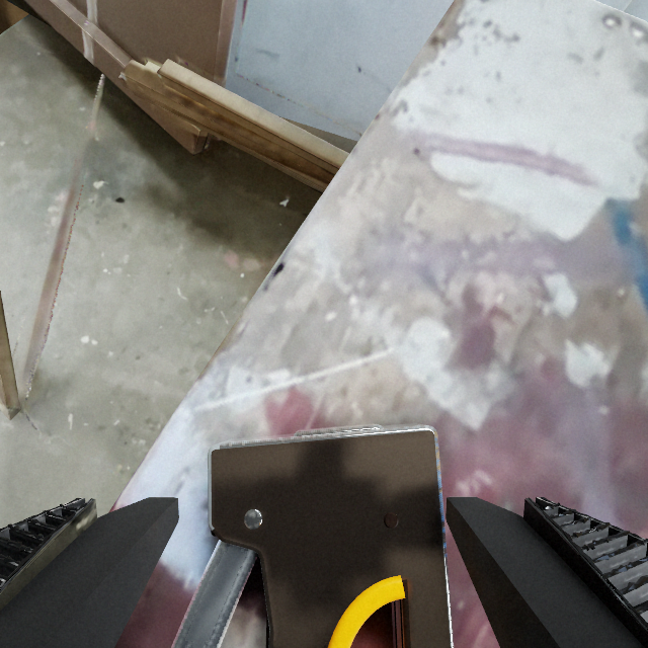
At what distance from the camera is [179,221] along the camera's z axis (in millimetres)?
699

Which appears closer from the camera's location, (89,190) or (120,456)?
(120,456)

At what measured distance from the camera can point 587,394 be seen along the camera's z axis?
0.144 meters

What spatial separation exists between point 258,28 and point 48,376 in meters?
0.752

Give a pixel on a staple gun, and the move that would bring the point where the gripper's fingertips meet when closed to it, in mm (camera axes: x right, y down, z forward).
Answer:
[339,530], offset (9, 11, -18)

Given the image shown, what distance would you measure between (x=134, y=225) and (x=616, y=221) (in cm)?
75.4

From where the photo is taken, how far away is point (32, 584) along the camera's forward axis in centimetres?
7.0

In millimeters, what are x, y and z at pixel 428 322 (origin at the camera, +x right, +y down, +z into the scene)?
(45, -1, 151)

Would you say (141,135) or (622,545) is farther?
(141,135)

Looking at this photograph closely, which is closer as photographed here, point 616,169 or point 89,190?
point 616,169

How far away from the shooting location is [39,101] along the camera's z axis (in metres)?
0.754

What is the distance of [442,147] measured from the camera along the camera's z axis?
0.172 m

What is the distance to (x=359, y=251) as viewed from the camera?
159mm

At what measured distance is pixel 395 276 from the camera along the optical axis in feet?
0.512

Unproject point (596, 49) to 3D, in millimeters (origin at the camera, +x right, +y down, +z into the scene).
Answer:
(146, -147, 186)

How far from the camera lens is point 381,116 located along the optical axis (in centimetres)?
17.6

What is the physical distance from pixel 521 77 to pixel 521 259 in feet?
0.339

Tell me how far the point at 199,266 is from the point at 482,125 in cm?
59.6
